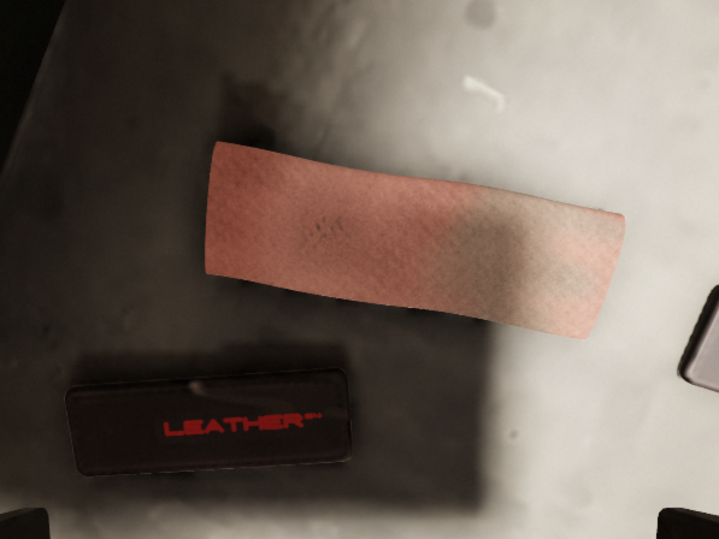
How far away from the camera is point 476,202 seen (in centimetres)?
12.9

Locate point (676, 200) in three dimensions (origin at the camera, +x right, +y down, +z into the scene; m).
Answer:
(0.068, -0.015, 0.137)

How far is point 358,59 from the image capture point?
5.08 inches

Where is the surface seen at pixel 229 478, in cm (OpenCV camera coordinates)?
(-3.1, 5.0, 14.5)

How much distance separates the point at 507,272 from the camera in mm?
131

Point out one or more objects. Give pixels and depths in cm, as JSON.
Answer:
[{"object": "reddish rectangular strip", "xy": [481, 227], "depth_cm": 12.9}, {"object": "leather tag", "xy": [134, 414], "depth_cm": 13.7}]

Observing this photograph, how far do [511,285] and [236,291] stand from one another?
60 mm

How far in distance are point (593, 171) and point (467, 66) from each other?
35 millimetres

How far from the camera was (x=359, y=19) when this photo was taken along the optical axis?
0.128m

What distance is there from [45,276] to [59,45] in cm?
5.1

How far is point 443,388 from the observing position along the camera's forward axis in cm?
14.3

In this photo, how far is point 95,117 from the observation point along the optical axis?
13.0 centimetres

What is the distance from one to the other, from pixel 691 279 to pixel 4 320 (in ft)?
0.511

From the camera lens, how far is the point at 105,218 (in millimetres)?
133

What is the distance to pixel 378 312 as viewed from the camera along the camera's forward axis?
0.139 m
